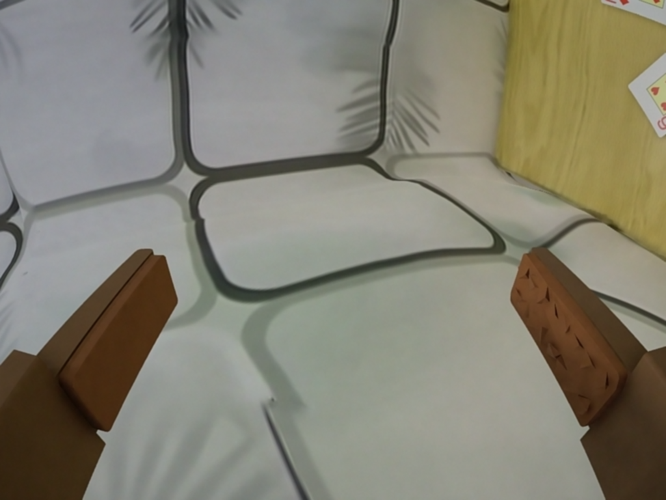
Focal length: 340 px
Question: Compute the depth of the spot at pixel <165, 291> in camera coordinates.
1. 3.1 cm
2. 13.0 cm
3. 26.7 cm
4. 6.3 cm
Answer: 4

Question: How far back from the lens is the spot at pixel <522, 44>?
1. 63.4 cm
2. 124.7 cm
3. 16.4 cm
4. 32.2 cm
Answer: 4

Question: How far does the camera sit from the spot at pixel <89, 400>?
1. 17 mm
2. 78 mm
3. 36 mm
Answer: 3

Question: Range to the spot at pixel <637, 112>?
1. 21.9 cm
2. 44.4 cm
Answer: 1

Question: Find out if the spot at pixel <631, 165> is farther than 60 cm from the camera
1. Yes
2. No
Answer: 2

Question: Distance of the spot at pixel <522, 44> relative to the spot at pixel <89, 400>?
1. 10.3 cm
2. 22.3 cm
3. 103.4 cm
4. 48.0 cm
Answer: 4

